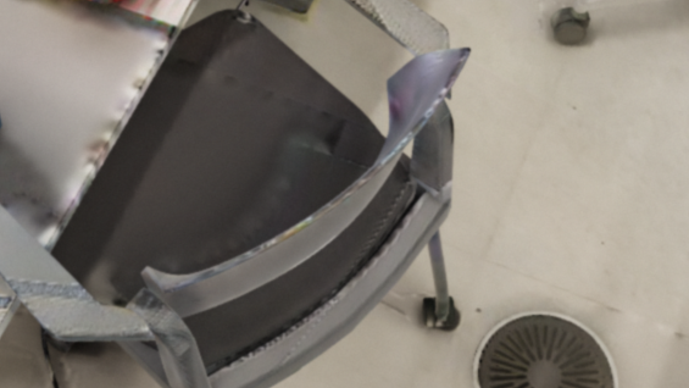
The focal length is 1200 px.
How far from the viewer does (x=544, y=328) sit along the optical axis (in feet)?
6.88

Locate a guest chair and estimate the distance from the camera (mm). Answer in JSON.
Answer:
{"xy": [244, 187], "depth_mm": 1673}

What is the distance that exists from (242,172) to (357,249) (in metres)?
0.20

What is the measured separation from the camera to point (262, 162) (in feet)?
5.55

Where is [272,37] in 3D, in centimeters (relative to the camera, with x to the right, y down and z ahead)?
(-10.9, -23.7, 180.6)

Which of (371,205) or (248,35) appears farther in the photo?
(248,35)

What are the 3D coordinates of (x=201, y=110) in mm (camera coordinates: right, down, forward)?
(-206, -121, 1736)

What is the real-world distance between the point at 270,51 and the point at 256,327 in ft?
1.45

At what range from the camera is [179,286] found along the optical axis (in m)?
1.25

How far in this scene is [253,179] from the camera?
1.68 metres

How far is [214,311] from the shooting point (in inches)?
62.31

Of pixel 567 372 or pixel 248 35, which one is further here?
pixel 567 372

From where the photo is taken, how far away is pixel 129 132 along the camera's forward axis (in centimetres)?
171.6

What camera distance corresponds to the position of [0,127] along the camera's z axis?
5.256 feet

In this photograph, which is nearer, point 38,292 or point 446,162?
point 38,292

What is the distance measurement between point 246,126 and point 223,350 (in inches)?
13.43

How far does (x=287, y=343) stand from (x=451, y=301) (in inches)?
21.90

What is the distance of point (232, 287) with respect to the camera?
4.603 feet
